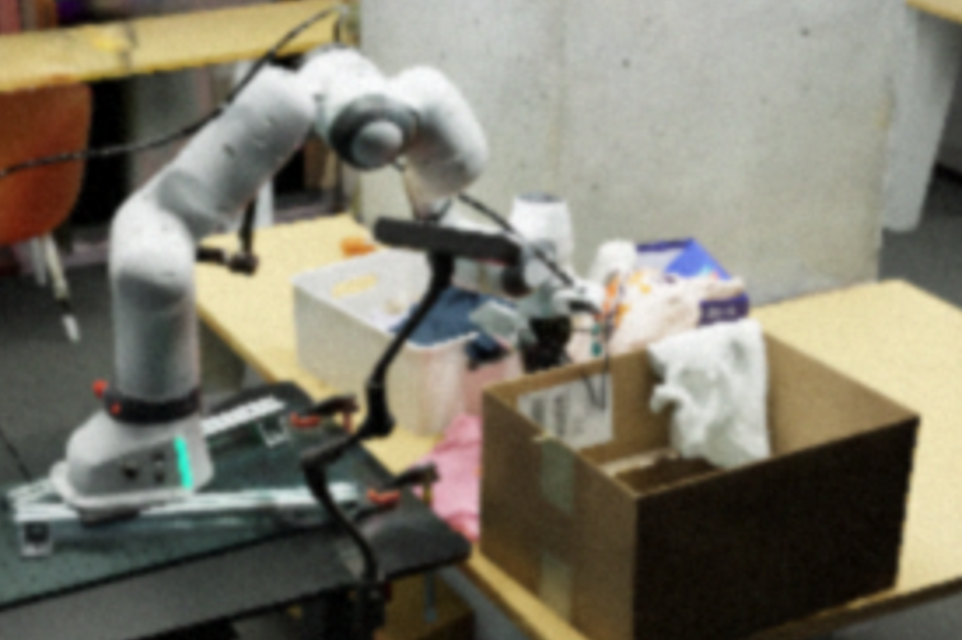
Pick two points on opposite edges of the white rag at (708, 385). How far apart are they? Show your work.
Physical size ≈ 20.2 cm
Opposite edges: (704, 329), (714, 464)
Size in the image = √((714 − 704)² + (464 − 329)²) = 135 px
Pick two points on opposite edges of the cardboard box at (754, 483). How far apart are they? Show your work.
Physical size ≈ 60.8 cm
Opposite edges: (479, 549), (915, 446)
Size in the image = √((915 − 479)² + (549 − 446)²) = 448 px
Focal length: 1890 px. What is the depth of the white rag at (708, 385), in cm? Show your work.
Depth = focal length × physical size ÷ size in the image = 1890 × 20.2 ÷ 135 = 282.8 cm
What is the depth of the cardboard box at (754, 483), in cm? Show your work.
Depth = focal length × physical size ÷ size in the image = 1890 × 60.8 ÷ 448 = 256.5 cm
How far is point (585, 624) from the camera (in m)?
2.485
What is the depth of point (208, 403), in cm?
296.9
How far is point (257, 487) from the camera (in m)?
2.687
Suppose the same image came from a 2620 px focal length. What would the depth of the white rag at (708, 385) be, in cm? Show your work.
Depth = focal length × physical size ÷ size in the image = 2620 × 20.2 ÷ 135 = 392.0 cm
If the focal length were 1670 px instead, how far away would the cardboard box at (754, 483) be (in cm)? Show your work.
Depth = focal length × physical size ÷ size in the image = 1670 × 60.8 ÷ 448 = 226.6 cm
